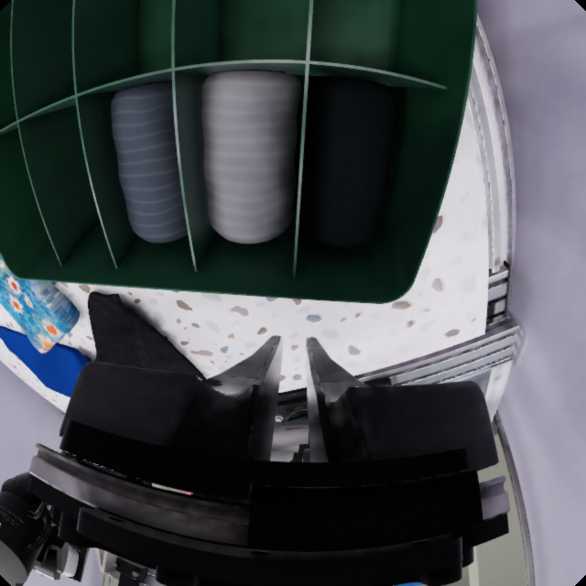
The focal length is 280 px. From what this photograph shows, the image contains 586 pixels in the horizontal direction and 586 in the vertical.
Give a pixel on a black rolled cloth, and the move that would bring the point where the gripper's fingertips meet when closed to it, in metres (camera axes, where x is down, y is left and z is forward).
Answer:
(342, 196), offset (-0.074, -0.027, 0.001)

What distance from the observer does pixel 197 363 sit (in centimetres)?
35.6

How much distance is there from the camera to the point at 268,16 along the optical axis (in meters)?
0.114

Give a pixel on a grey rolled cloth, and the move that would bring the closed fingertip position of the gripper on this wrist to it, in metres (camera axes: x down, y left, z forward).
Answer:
(256,195), offset (-0.075, 0.020, 0.002)

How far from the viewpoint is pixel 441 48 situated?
0.268 ft

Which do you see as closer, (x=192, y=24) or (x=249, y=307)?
(x=192, y=24)

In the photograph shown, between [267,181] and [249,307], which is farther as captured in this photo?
[249,307]

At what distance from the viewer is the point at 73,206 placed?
0.548 feet

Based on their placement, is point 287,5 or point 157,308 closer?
point 287,5

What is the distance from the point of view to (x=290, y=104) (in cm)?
12.6

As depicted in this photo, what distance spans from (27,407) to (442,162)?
109.1 cm

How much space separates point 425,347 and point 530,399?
0.657ft

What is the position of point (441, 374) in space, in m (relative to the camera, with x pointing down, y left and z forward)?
(0.117, -0.215, 0.353)

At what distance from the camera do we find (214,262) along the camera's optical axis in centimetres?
17.0

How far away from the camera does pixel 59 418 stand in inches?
25.32

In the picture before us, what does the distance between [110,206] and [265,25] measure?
15.3 cm

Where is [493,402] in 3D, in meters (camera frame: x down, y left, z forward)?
(0.215, -0.393, 0.423)

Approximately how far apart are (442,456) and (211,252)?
0.568 ft

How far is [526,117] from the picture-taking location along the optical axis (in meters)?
0.137
